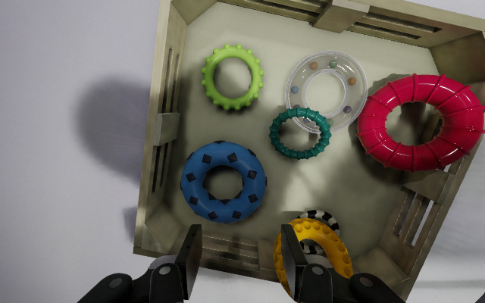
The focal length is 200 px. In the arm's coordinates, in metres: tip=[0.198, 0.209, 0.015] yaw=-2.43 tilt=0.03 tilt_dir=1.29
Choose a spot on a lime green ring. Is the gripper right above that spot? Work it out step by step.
Lime green ring: at (246, 57)
Where the gripper would land: (243, 185)
Offset right in the picture ≈ 0.003 m
Offset up in the picture ≈ 0.136 m
Picture right, in the arm's axes = (cos(yaw), sin(yaw)) = (cos(-2.43), sin(-2.43)) = (-0.757, -0.653)
Picture up, in the arm's axes = (-sin(yaw), cos(yaw)) = (0.653, -0.757)
Move = offset right · picture right + offset up · picture up = 0.003 · (-0.757, -0.653) + 0.136 · (0.653, -0.757) = (0.087, -0.105) m
New position = tip + move = (0.198, 0.209) + (0.087, -0.105) = (0.285, 0.104) m
Distance to move = √(0.087² + (-0.105)²) = 0.136 m
Lined up (within 0.02 m)? 0.136 ≥ 0.02, so no
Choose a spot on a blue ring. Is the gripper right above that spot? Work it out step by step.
Blue ring: at (203, 161)
Where the gripper would land: (243, 185)
Offset right in the picture ≈ -0.041 m
Offset up in the picture ≈ 0.030 m
Picture right, in the arm's axes = (cos(yaw), sin(yaw)) = (cos(-2.43), sin(-2.43)) = (-0.757, -0.653)
Picture up, in the arm's axes = (-sin(yaw), cos(yaw)) = (0.653, -0.757)
Move = offset right · picture right + offset up · picture up = -0.041 · (-0.757, -0.653) + 0.030 · (0.653, -0.757) = (0.051, 0.004) m
New position = tip + move = (0.198, 0.209) + (0.051, 0.004) = (0.249, 0.213) m
Distance to move = √(0.051² + 0.004²) = 0.051 m
Lined up (within 0.02 m)? 0.051 ≥ 0.02, so no
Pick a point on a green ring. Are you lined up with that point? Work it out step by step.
Green ring: at (276, 143)
Where the gripper would land: (243, 185)
Offset right in the picture ≈ 0.036 m
Offset up in the picture ≈ 0.047 m
Picture right, in the arm's axes = (cos(yaw), sin(yaw)) = (cos(-2.43), sin(-2.43)) = (-0.757, -0.653)
Picture up, in the arm's axes = (-sin(yaw), cos(yaw)) = (0.653, -0.757)
Move = offset right · picture right + offset up · picture up = 0.036 · (-0.757, -0.653) + 0.047 · (0.653, -0.757) = (0.003, -0.059) m
New position = tip + move = (0.198, 0.209) + (0.003, -0.059) = (0.201, 0.150) m
Distance to move = √(0.003² + (-0.059)²) = 0.059 m
Lined up (within 0.02 m)? 0.059 ≥ 0.02, so no
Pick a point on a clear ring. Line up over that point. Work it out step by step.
Clear ring: at (314, 64)
Where the gripper would land: (243, 185)
Offset right in the picture ≈ 0.068 m
Offset up in the picture ≈ 0.126 m
Picture right, in the arm's axes = (cos(yaw), sin(yaw)) = (cos(-2.43), sin(-2.43)) = (-0.757, -0.653)
Picture up, in the arm's axes = (-sin(yaw), cos(yaw)) = (0.653, -0.757)
Move = offset right · picture right + offset up · picture up = 0.068 · (-0.757, -0.653) + 0.126 · (0.653, -0.757) = (0.031, -0.140) m
New position = tip + move = (0.198, 0.209) + (0.031, -0.140) = (0.229, 0.069) m
Distance to move = √(0.031² + (-0.140)²) = 0.143 m
Lined up before the move (within 0.02 m)? 0.143 ≥ 0.02, so no
